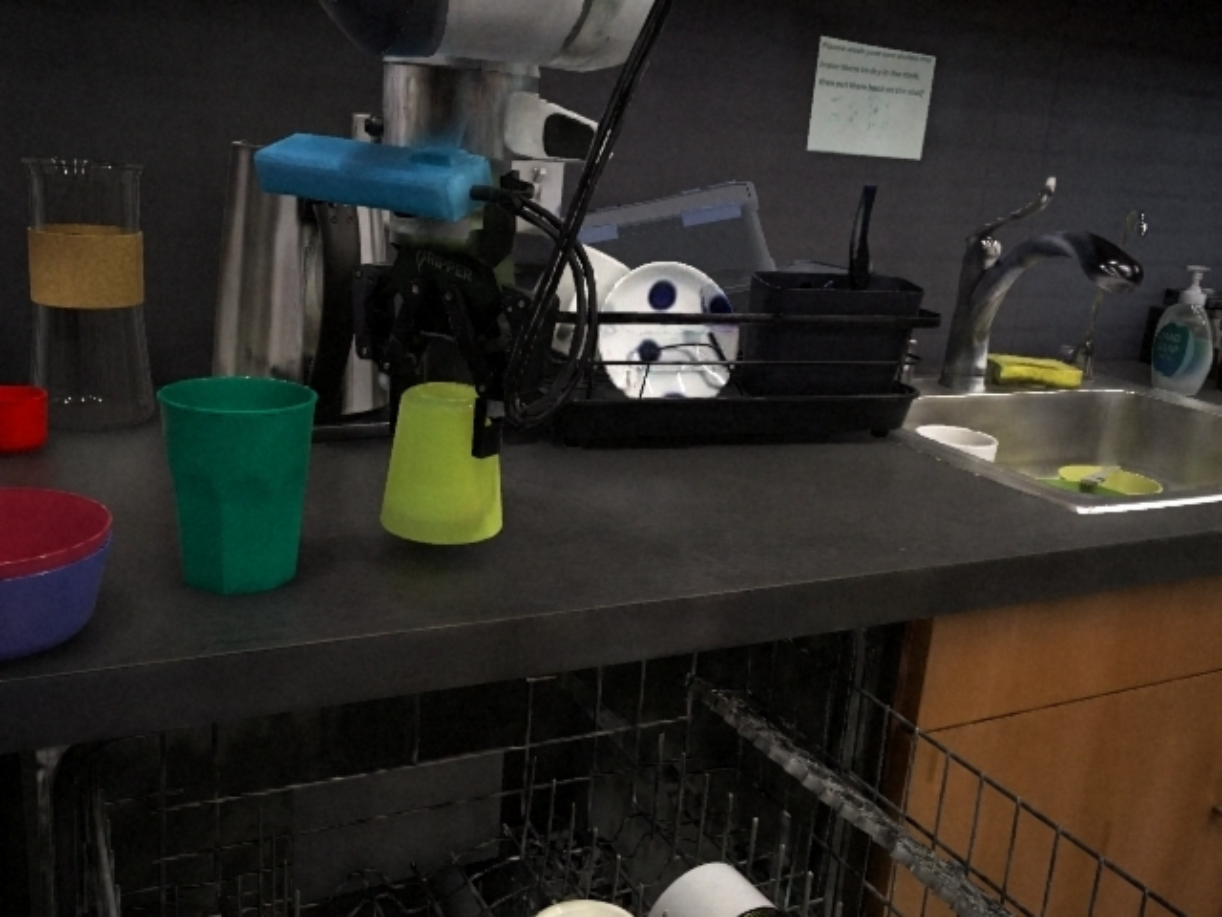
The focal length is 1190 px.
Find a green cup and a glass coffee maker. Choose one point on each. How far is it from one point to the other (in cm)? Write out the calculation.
Green cup: at (214, 459), depth ~ 64.7 cm
Glass coffee maker: at (67, 362), depth ~ 95.7 cm
Offset in the image plane ~ 23.5 cm
Depth offset = 95.7 - 64.7 = 31.0 cm
Total distance = sqrt(offset in the image plane**2 + depth offset**2) = sqrt(23.5**2 + 31.0**2) = 38.9 cm
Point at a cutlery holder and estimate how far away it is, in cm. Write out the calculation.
Pixel: (883, 297)
Opposite edges: (748, 292), (923, 295)
Span in the image = sqrt((923 - 748)**2 + (295 - 292)**2) = 175 px
True span ~ 16.7 cm
Depth = focal length * true span / span in the image = 1190 * 16.7 / 175 = 113.6 cm
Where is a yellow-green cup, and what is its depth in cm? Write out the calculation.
Pixel: (455, 507)
Opposite edges: (441, 382), (441, 544)
Span in the image = 544 - 382 = 162 px
True span ~ 10.2 cm
Depth = focal length * true span / span in the image = 1190 * 10.2 / 162 = 74.9 cm
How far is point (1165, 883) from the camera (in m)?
1.117
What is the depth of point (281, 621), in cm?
64.9
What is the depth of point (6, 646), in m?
0.569
